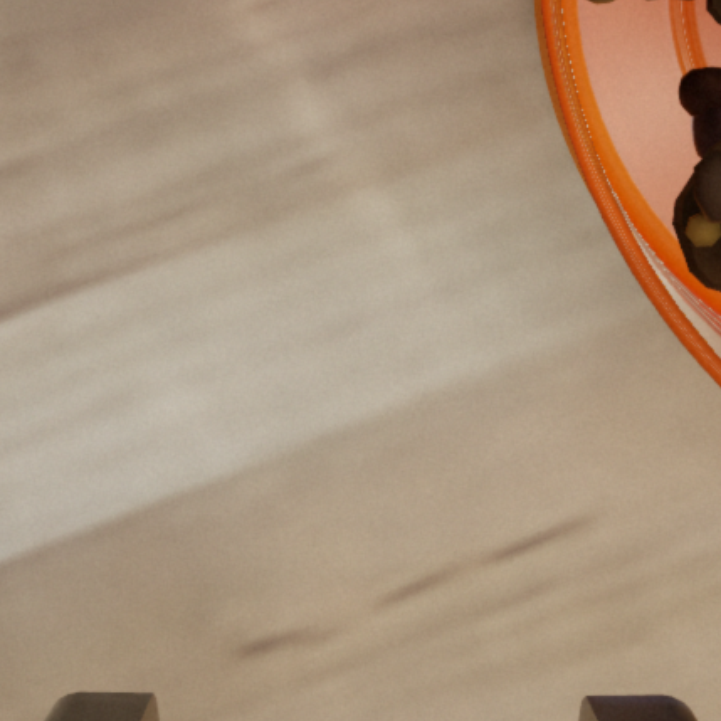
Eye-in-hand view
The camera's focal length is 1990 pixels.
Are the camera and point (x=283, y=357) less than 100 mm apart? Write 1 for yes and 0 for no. 0
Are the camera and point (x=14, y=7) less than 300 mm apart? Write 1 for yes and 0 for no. 1
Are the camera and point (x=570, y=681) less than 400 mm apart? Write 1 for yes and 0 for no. 1
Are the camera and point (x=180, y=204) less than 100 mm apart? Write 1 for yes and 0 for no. 0
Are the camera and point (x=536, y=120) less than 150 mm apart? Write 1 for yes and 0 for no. 0
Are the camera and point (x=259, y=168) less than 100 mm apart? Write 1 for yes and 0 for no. 0
